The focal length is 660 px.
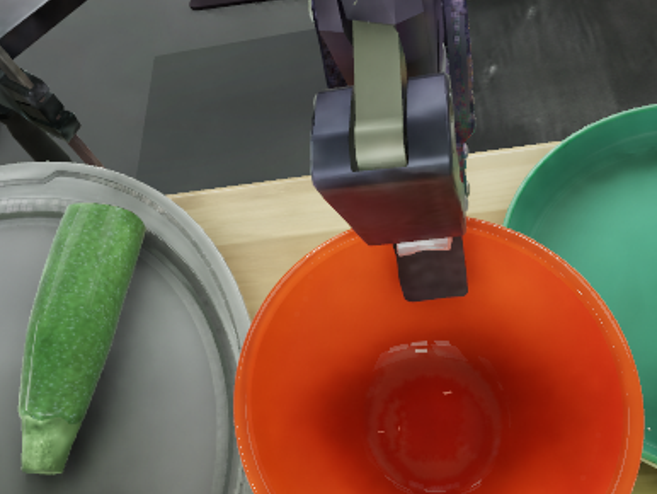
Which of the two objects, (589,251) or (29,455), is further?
(589,251)

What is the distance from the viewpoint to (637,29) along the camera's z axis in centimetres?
140.5

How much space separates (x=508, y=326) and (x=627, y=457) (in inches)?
2.44

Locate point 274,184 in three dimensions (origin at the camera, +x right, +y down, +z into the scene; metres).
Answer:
(-0.030, -0.035, 0.374)

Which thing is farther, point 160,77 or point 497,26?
point 160,77

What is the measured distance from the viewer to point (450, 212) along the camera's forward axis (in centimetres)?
14.7

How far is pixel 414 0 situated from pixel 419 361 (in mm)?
141

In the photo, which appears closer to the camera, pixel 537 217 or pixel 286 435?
pixel 286 435

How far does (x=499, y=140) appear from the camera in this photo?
51.86 inches

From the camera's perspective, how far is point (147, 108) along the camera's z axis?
5.120 feet

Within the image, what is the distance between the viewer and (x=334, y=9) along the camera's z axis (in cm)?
12.8

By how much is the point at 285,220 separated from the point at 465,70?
211mm

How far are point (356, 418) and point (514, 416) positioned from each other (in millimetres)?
53

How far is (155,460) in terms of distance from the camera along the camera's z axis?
0.30 meters

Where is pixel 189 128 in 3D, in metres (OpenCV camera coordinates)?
(-0.309, -0.264, 1.498)

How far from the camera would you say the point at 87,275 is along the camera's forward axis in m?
0.32

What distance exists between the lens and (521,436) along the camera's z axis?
212mm
